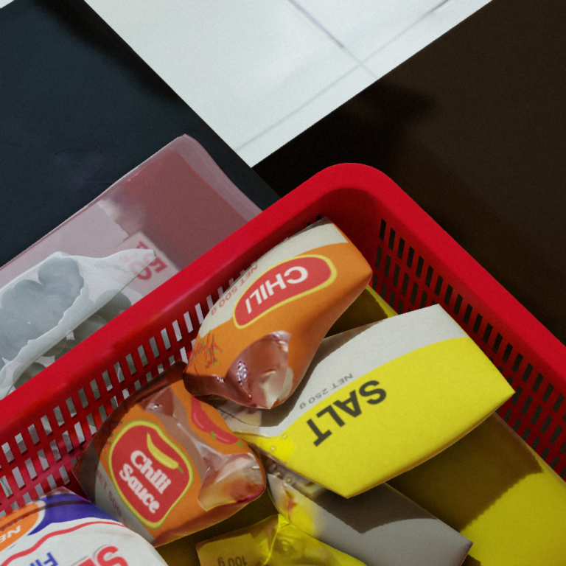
If you stretched a string from the red basket at 334,187 straight to the yellow salt packet at 371,392, how long would it be in cm? Number only.
13.6
What's the distance from my viewpoint to the orange sauce pouch at 273,305 in cm? Number only.
83.4
I'm curious how wide the orange sauce pouch at 273,305 is. I need it in cm. Number only.
6.4
How far away from the viewer does the red basket sit in cm? Number only.
88.9
